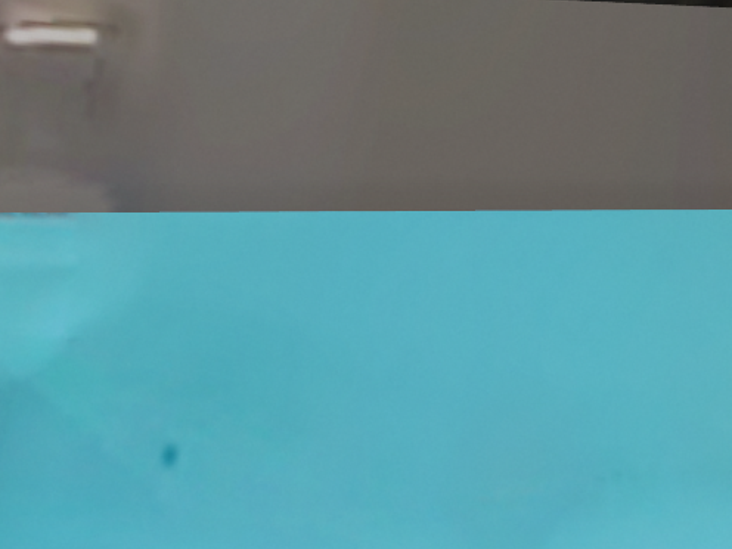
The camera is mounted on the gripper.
**Question:** Along the viewing direction, how far away is the surface at (337, 368)?
**Answer:** Approximately 5.0 inches

**Question:** Tell me how far it is between the surface at (64, 419) and the surface at (180, 242).
**Answer:** Approximately 0.8 inches

**Question:** Measure how far the surface at (337, 368) and the surface at (250, 501) are from each other.
**Answer:** Approximately 0.6 inches

**Question:** Tell me how far into the scene the surface at (250, 501) sits, measured from the camera.
**Answer:** Approximately 5.0 inches

